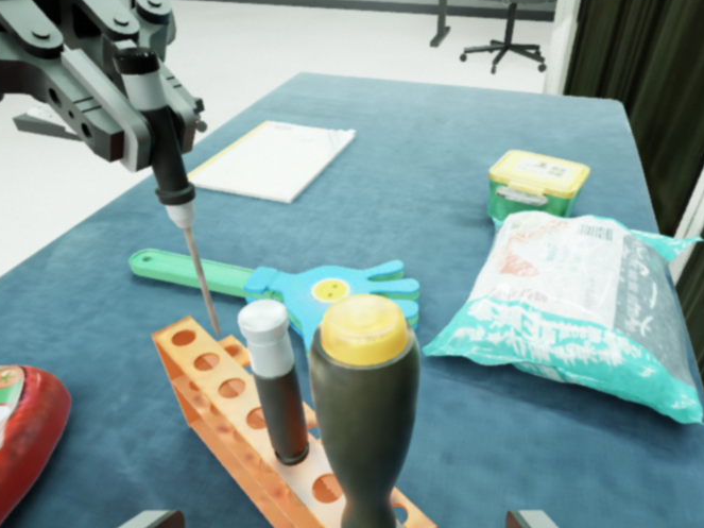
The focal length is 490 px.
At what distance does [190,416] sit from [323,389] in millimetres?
232

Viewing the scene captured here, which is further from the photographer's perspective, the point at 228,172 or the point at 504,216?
the point at 228,172

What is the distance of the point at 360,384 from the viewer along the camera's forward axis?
0.398 ft

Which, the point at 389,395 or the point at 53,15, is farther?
the point at 53,15

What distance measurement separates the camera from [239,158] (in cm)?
66.9

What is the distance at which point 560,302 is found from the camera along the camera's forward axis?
1.098 feet

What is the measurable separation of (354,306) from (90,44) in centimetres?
15.8

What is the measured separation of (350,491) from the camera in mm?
152

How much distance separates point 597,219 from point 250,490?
369 mm

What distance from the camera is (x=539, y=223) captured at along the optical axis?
0.431 m

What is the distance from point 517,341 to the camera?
1.096 ft

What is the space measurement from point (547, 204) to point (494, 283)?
15.9 centimetres

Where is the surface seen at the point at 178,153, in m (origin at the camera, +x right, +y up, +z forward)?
(-0.062, 0.039, 0.190)

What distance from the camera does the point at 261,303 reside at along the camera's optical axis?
6.76 inches

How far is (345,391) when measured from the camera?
4.84 inches

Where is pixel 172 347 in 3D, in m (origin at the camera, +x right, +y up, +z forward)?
(-0.096, -0.047, 0.273)

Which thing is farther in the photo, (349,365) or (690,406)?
(690,406)
